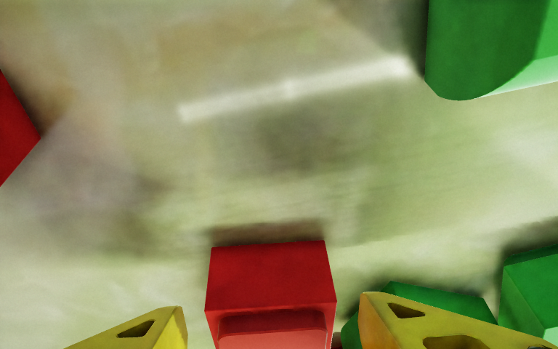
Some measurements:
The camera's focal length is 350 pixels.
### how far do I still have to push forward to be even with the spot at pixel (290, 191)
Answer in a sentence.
It's 10 millimeters.

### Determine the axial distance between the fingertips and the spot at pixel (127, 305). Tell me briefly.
19 millimeters ahead.

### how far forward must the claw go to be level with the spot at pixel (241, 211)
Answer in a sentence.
The spot at pixel (241, 211) is 11 millimeters ahead.

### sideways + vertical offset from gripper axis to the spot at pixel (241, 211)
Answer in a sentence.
Go 8 millimeters left and 23 millimeters up.

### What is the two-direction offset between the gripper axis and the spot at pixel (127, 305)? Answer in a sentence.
Move 47 millimeters left and 17 millimeters down.

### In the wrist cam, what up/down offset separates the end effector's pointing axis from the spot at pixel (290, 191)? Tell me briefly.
Target offset 30 millimeters up.

